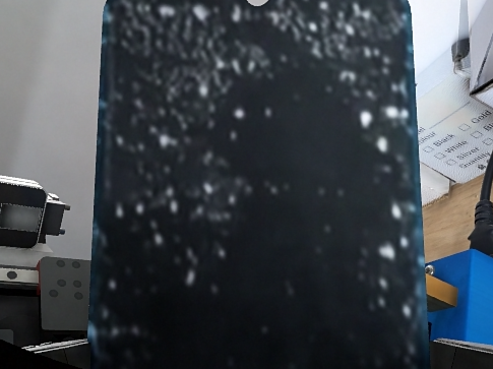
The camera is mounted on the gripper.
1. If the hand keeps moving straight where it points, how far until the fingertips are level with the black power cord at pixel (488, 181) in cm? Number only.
22.4
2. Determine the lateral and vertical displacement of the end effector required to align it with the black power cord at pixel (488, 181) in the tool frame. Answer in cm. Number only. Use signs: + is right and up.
(+13.5, -8.8)
